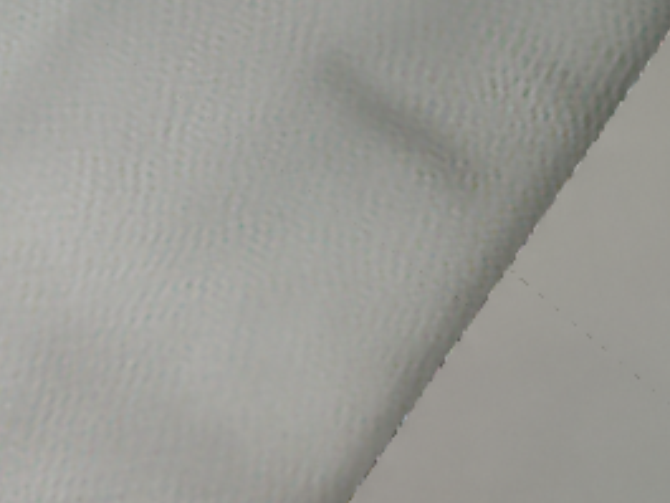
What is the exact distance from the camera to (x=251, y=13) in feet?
0.632

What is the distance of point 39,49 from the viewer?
0.185 m

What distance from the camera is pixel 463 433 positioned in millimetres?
151

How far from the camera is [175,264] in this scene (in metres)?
0.177

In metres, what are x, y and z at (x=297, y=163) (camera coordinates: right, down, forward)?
(-0.007, -0.017, 0.186)

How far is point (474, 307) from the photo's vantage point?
0.183 m

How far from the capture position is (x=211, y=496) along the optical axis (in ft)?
0.547

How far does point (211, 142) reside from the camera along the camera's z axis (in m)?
0.184

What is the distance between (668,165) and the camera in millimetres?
169

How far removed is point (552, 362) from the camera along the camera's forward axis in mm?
157

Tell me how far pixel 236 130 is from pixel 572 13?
73mm

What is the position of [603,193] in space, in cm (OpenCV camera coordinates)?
(4.4, -0.9, 16.5)

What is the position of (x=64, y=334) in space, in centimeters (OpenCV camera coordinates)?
(-4.9, 1.5, 17.1)
